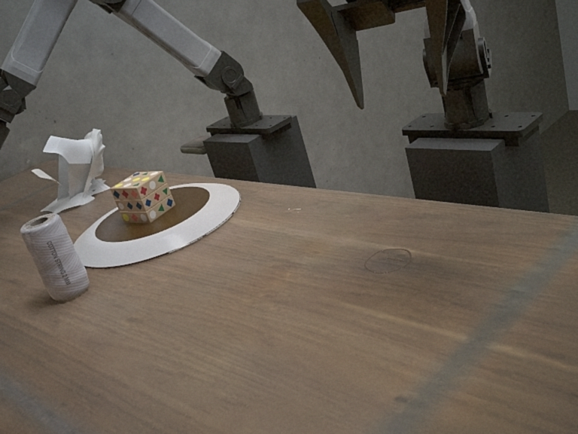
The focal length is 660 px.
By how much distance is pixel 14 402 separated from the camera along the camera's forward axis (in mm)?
631

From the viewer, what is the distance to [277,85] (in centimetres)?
201.4

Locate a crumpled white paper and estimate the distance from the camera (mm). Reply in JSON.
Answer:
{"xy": [88, 160], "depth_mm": 1150}

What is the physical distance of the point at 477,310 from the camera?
1.847ft

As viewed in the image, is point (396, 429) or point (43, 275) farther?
point (43, 275)

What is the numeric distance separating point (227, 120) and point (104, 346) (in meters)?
0.772

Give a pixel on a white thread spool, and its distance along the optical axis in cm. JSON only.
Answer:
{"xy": [56, 273], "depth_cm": 79.1}

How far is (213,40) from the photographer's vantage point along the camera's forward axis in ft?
6.036

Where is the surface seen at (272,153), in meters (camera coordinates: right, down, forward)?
(-0.032, -0.124, 1.282)

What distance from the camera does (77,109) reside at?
159.1cm

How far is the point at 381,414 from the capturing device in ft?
1.577

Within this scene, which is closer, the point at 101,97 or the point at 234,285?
the point at 234,285

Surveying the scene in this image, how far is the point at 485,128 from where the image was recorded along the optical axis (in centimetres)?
91.9

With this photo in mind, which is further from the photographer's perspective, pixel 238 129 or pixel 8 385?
pixel 238 129

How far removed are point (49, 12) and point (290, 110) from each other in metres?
1.060

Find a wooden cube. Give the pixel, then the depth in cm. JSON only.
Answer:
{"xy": [155, 197], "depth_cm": 93.2}

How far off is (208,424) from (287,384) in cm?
7.1

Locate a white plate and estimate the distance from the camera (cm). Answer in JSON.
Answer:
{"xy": [119, 239], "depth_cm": 90.0}

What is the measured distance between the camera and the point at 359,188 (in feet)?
7.597

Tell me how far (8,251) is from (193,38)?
49.5cm

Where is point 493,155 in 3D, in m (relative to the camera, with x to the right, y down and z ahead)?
(0.276, -0.083, 0.885)
